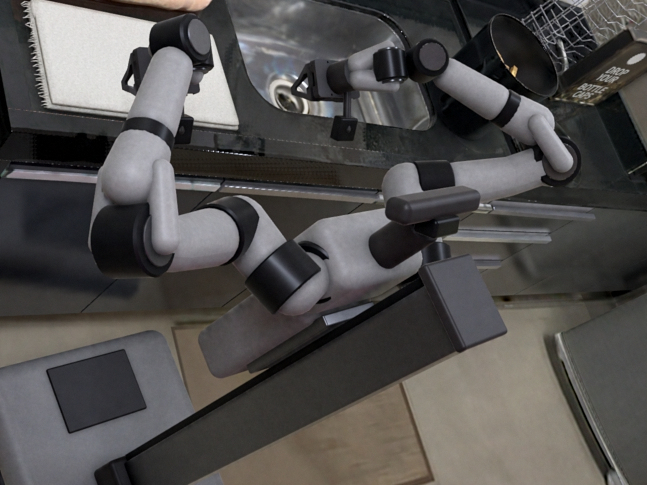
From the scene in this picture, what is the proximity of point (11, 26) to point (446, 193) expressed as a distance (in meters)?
0.72

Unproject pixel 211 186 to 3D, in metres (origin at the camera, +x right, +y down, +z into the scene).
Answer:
(-0.210, -0.105, 1.645)

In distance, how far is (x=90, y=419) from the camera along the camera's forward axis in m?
1.91

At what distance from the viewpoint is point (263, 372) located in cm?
148.1

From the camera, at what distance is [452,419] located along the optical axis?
290.9 cm

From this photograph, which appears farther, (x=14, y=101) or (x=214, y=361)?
(x=214, y=361)

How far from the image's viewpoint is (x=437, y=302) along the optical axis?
3.884 feet

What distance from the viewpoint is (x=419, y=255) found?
4.462 ft

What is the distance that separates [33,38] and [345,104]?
0.52m

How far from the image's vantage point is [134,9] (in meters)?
1.57

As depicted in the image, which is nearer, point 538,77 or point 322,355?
point 322,355

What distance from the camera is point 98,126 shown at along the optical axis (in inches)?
54.00

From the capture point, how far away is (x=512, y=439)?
3.05m

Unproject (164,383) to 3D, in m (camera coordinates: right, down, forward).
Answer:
(-0.377, 0.333, 2.067)

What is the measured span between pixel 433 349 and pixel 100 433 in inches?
39.01

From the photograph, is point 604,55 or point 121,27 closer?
point 121,27

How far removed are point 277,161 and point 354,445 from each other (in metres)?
1.25
